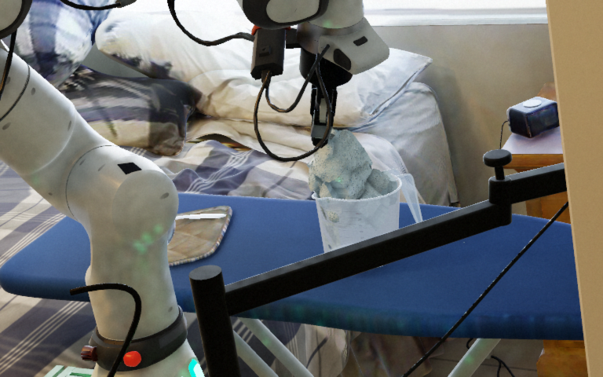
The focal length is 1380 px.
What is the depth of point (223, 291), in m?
1.453
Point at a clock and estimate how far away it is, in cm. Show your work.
Pixel: (529, 124)
Endpoints: (526, 100), (540, 134)
Span in the image = √((540 - 526)² + (134 - 100)²) = 37 px
Actual span ≈ 8.6 cm
Distance = focal length × actual span / span in the image = 1380 × 8.6 / 37 = 320.8 cm
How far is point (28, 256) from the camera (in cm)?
235.8
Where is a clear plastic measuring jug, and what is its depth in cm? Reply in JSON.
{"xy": [352, 212], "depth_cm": 196.0}
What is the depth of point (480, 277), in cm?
194.2
